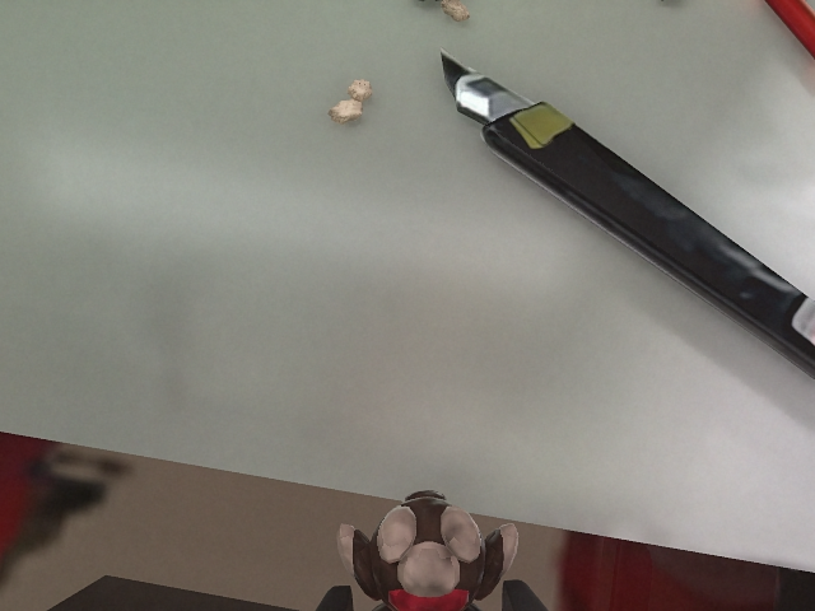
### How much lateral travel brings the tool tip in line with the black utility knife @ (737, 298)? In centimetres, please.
right by 8.1

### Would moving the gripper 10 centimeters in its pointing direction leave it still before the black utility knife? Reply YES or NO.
NO.

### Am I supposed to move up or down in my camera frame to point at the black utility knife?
up

